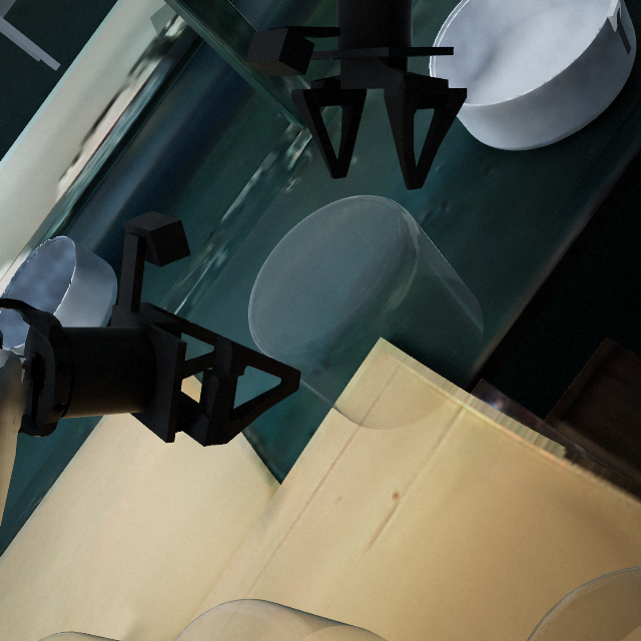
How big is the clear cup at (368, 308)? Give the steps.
Real size ≈ 19.2 cm
Edges: (281, 239), (462, 383)
Size in pixels = √((462 − 281)² + (383 − 239)²) = 231 px
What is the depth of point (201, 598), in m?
0.667
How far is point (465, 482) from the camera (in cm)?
55.2
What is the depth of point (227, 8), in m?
0.787
